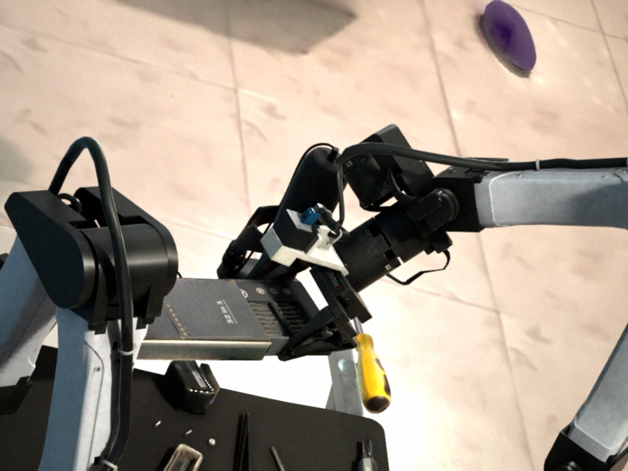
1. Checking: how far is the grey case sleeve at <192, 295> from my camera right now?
roughly 2.2 m
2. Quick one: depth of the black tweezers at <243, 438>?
roughly 2.2 m
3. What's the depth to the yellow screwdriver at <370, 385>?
roughly 2.3 m
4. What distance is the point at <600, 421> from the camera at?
roughly 2.2 m
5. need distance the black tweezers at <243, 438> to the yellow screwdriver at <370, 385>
roughly 0.2 m
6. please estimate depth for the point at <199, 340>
roughly 2.2 m
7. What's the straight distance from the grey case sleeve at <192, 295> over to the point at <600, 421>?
roughly 0.4 m
